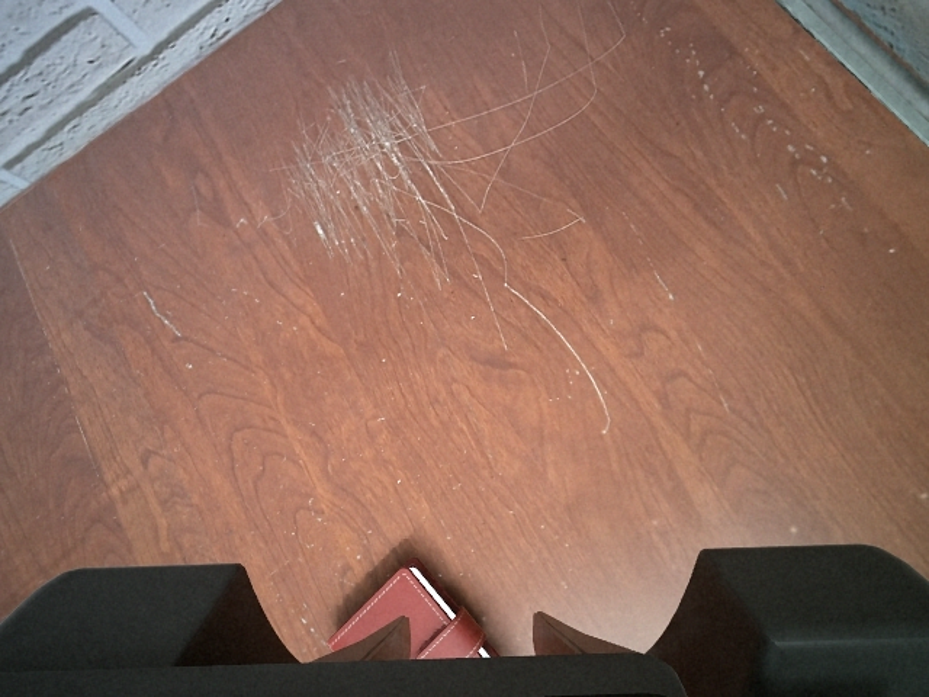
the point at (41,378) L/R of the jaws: Left
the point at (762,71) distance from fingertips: 36 centimeters
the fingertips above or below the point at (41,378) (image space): Below
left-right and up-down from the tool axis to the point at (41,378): 34 centimeters to the left, 2 centimeters down
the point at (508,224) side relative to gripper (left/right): Right
